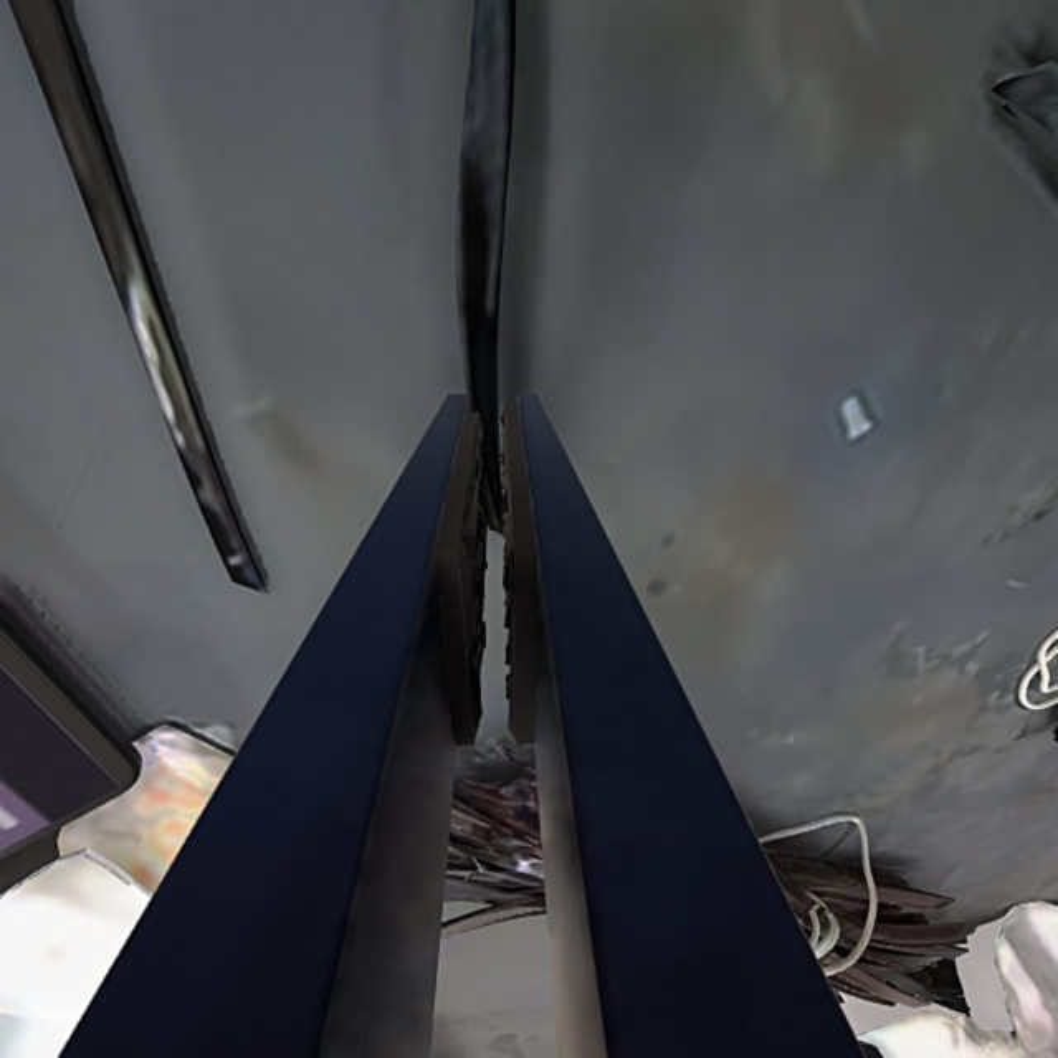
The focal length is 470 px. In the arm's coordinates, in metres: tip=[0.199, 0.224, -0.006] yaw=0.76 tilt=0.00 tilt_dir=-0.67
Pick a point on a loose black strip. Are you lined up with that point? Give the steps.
Loose black strip: at (111, 222)
Going straight down, the gripper lands at: (495, 433)
Error right in the picture ≈ -0.064 m
Error up in the picture ≈ 0.040 m
Picture right, in the arm's axes = (cos(yaw), sin(yaw)) = (cos(0.76), sin(0.76)) = (0.725, 0.689)
Picture up, in the arm's axes = (-sin(yaw), cos(yaw)) = (-0.689, 0.725)
Move = error right * picture right + error up * picture up = -0.064 * (0.725, 0.689) + 0.040 * (-0.689, 0.725) = (-0.074, -0.015) m
New position = tip + move = (0.199, 0.224) + (-0.074, -0.015) = (0.125, 0.209) m
Distance to move = sqrt((-0.074)^2 + (-0.015)^2) = 0.076 m
Lined up (within 0.02 m)? 0.076 >= 0.02, so no
